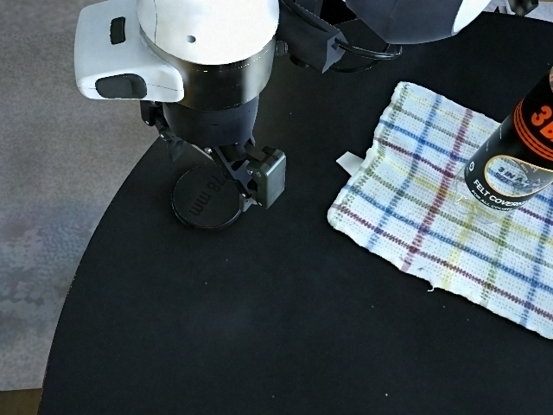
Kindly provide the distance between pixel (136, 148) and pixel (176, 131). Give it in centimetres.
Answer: 111.0 cm
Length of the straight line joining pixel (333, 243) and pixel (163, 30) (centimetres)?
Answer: 31.2 cm
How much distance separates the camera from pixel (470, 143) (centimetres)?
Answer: 58.5 cm
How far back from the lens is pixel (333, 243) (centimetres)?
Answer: 51.2 cm
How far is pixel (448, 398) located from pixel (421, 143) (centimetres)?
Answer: 29.2 cm
